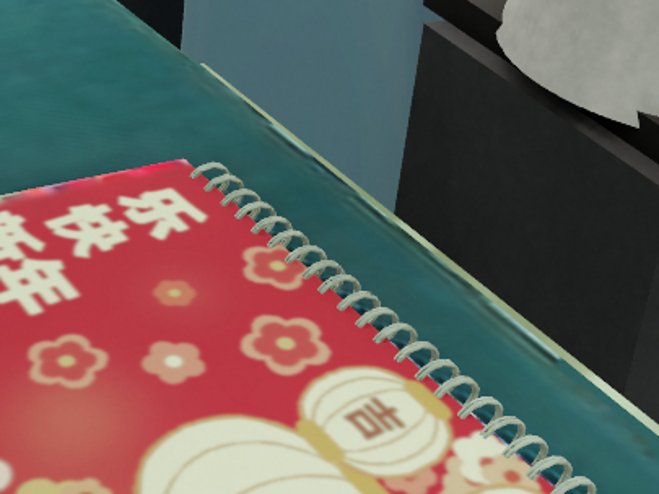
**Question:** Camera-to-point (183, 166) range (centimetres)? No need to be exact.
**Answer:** The distance from the camera to point (183, 166) is 50 cm.

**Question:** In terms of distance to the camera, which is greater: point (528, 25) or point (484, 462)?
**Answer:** Depth comparison of point (528, 25) and point (484, 462): the farther is point (528, 25).

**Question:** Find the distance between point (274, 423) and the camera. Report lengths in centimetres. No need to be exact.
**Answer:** The z-distance from the camera to point (274, 423) is 40 cm.

